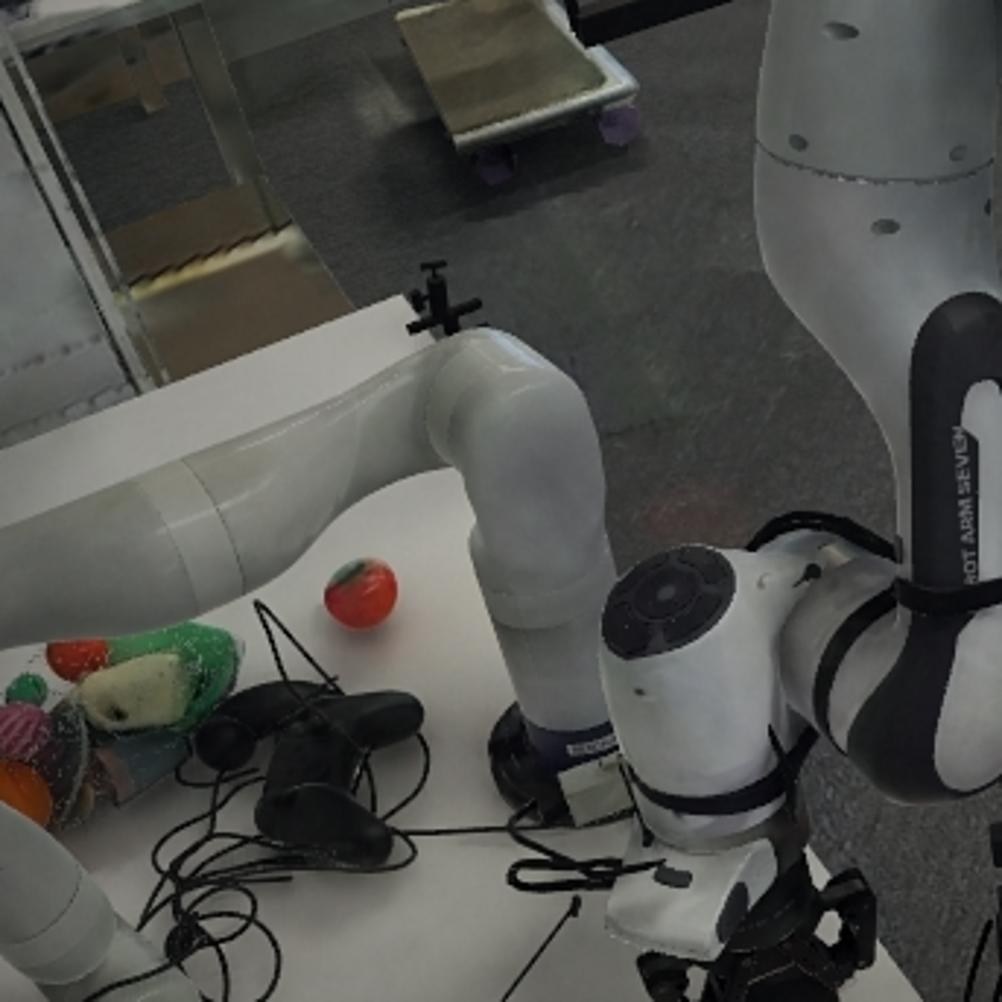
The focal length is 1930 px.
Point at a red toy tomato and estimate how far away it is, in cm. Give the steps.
Position in the image: (375, 597)
Endpoints: (324, 594), (397, 594)
Size in the image = 397 − 324 = 73 px
Actual size ≈ 5.8 cm
Distance = focal length × actual size ÷ size in the image = 1930 × 5.8 ÷ 73 = 153.3 cm
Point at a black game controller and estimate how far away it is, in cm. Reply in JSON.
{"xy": [296, 763], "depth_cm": 140.5}
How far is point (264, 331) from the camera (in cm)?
241.6
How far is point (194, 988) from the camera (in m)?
1.265
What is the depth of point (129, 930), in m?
1.291
